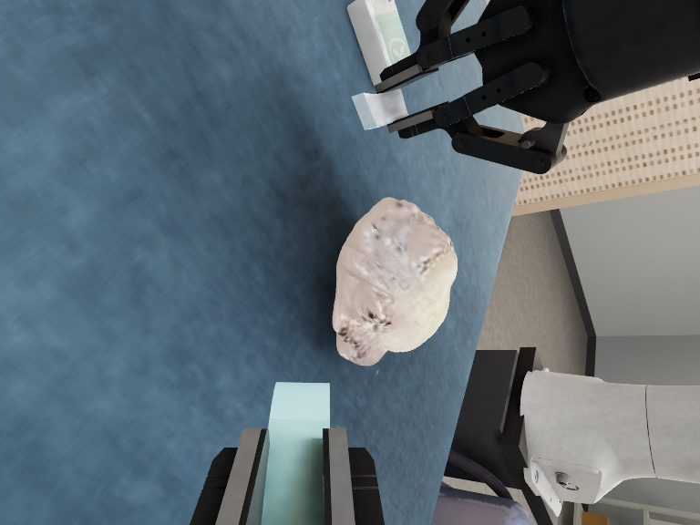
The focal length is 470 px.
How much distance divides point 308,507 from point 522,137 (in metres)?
0.223

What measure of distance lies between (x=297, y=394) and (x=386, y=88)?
0.711 feet

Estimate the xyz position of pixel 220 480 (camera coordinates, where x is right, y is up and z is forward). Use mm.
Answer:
(-33, -55, 117)

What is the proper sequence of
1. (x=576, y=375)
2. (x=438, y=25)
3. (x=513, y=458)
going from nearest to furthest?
(x=438, y=25)
(x=513, y=458)
(x=576, y=375)

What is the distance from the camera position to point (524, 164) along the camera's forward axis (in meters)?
0.264

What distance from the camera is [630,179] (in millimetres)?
1212

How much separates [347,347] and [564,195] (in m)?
1.169

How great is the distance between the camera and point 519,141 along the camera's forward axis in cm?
26.8

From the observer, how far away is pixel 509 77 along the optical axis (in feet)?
0.803

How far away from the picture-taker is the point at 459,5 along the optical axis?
0.270 m

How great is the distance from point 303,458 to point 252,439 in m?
0.017

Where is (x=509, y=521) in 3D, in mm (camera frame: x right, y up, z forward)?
(190, -311, 572)

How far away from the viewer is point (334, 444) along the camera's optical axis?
12.5 cm

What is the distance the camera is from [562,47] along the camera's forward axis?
231 mm

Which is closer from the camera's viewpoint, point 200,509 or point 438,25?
point 200,509

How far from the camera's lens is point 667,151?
114.4cm

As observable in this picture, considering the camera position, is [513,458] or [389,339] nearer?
[389,339]
